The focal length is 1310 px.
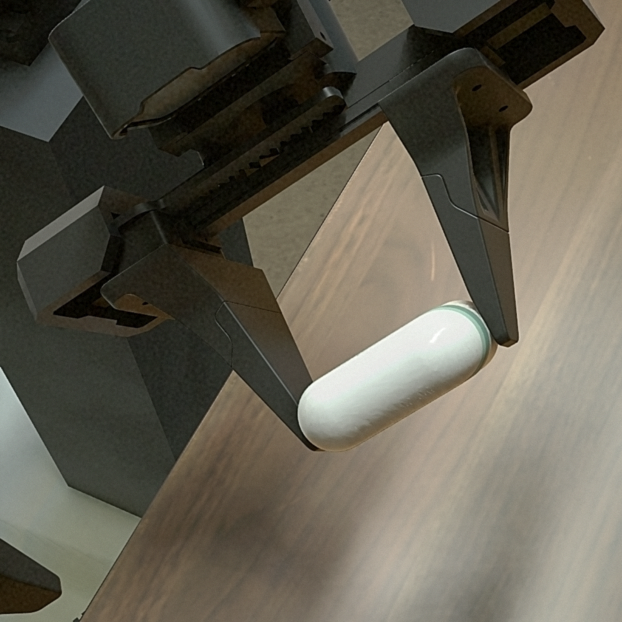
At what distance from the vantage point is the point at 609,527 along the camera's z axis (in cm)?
51.2

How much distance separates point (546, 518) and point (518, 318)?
95 millimetres

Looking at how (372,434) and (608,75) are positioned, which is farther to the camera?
(608,75)

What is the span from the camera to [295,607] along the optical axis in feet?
1.66

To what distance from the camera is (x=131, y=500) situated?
3.510 ft

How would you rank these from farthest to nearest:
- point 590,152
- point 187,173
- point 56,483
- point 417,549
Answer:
point 56,483
point 187,173
point 590,152
point 417,549

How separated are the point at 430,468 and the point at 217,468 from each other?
0.288 feet

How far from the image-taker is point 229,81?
1.240ft

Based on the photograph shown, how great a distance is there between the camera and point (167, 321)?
85.5cm

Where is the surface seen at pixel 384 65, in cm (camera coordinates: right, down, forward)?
(2.2, -7.2, 38.3)

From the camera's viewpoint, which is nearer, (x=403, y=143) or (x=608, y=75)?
(x=403, y=143)

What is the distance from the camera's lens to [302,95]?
399 mm

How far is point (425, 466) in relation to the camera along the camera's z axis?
53.4cm

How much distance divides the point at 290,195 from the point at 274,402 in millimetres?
1378

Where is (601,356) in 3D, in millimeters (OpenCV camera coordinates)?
(123, 19, 555)

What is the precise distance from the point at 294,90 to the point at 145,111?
5.9cm

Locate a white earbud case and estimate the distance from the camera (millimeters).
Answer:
[384, 392], 350 millimeters

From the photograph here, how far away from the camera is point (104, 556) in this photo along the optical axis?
1080mm
